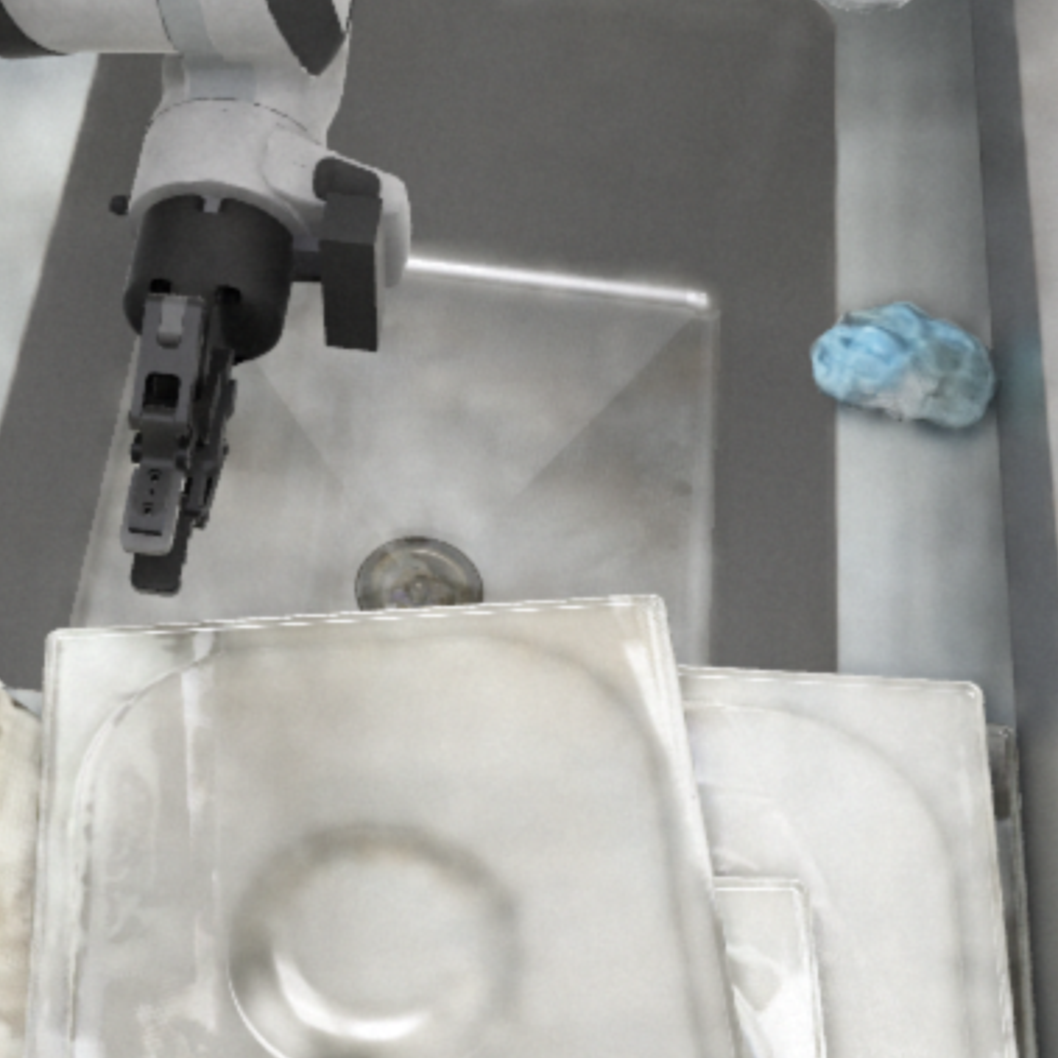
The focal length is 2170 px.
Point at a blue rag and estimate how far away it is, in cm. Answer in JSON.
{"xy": [953, 383], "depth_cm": 101.6}
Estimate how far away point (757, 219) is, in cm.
131.4
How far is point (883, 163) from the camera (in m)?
1.11
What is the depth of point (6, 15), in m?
0.97
